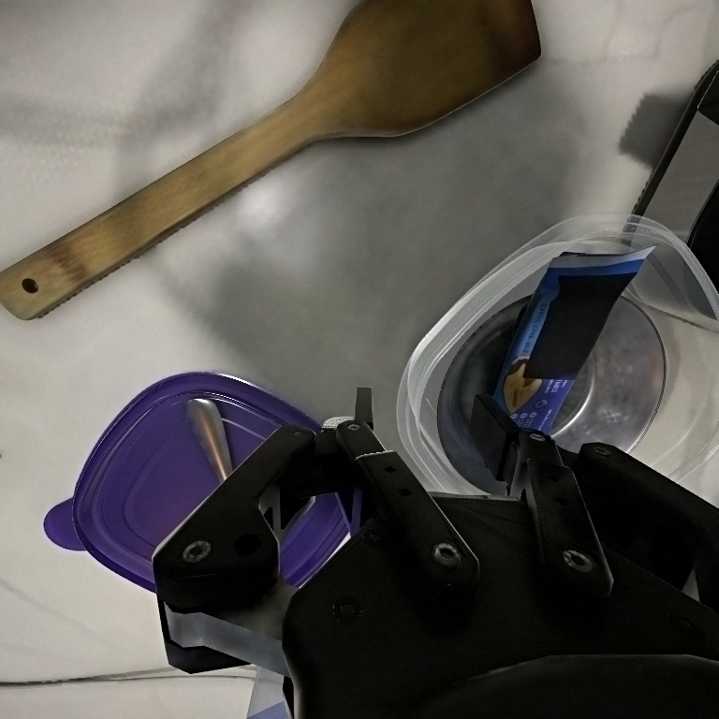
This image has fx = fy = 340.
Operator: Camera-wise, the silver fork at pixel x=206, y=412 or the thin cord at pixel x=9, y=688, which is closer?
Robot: The silver fork
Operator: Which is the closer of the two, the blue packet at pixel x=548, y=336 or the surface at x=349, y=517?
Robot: The surface at x=349, y=517
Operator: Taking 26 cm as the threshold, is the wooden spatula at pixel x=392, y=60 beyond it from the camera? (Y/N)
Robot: N
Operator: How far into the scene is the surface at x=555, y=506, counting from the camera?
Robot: About 7.9 cm
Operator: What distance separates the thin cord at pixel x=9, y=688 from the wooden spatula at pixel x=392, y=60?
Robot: About 49.9 cm
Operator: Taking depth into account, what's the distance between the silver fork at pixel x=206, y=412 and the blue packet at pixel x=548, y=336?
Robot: About 19.4 cm
